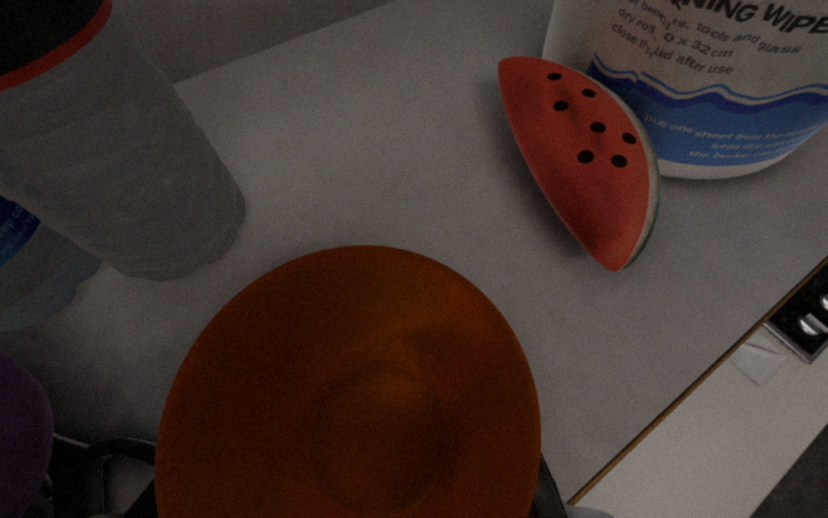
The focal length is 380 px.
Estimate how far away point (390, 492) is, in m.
0.138
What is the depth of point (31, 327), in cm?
17.1
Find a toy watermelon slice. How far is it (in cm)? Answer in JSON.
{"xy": [615, 223], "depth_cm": 14.9}
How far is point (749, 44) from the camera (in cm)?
14.6
